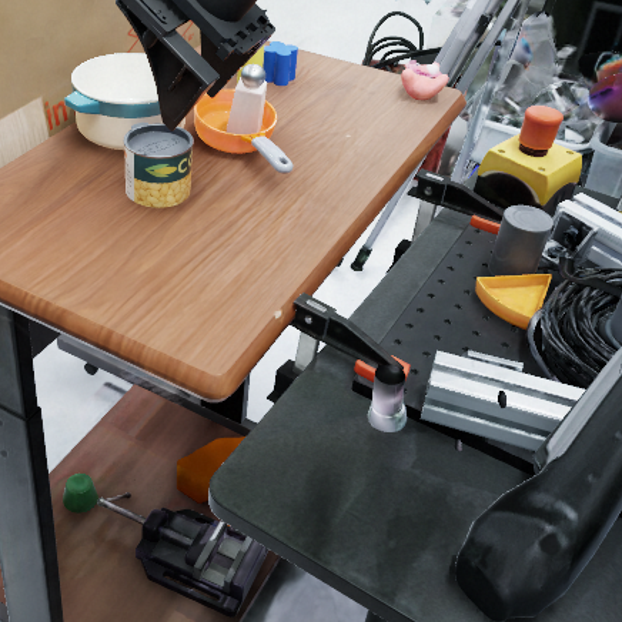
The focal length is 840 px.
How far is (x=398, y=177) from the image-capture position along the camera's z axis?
2.905 feet

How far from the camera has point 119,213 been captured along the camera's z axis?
77.1cm

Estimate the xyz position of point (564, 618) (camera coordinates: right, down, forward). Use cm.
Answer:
(15.4, 19.0, 57.0)

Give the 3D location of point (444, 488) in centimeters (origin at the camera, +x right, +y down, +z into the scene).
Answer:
(9.2, 12.6, 63.4)

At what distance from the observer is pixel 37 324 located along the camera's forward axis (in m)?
0.871

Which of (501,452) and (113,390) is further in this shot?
(113,390)

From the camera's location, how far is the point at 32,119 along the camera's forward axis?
875 mm

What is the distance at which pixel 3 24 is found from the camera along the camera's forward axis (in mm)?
807

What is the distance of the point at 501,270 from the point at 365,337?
0.610ft

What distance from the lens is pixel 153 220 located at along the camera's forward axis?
769 millimetres

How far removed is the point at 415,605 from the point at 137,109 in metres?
0.527

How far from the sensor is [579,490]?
56.9 cm

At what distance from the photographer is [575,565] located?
55.0cm

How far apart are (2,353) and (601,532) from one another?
1.793ft

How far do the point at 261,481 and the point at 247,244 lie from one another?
0.231m
